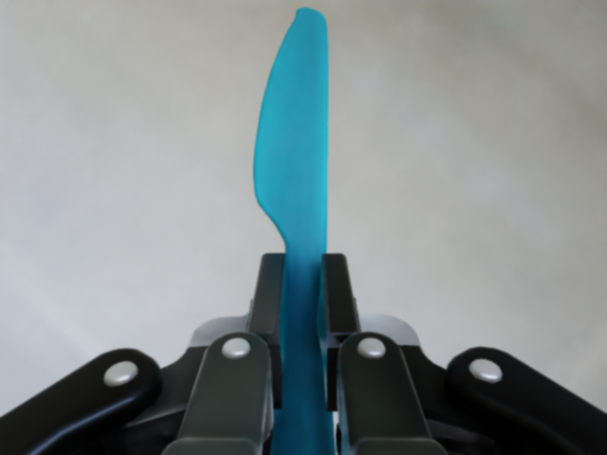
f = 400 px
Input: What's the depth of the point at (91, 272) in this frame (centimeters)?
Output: approx. 25.3 cm
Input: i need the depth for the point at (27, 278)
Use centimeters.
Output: approx. 25.1 cm
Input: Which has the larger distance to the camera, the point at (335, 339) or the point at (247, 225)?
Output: the point at (247, 225)
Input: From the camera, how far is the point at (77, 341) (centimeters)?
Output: approx. 24.4 cm
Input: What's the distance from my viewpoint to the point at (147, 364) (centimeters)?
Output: approx. 6.8 cm
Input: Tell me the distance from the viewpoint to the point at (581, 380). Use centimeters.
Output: approx. 24.1 cm
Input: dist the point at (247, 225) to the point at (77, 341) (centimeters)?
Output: approx. 12.6 cm
